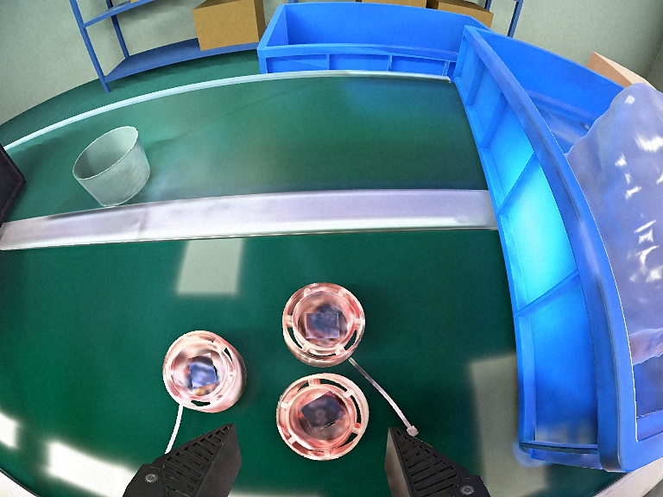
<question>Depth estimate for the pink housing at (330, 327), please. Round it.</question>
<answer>approx. 20cm</answer>
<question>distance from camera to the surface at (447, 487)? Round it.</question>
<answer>approx. 8cm</answer>
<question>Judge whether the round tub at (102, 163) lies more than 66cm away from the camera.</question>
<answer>no</answer>
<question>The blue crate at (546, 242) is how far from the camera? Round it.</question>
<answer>approx. 20cm</answer>
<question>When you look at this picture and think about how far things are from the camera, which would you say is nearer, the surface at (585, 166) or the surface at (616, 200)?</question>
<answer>the surface at (616, 200)</answer>
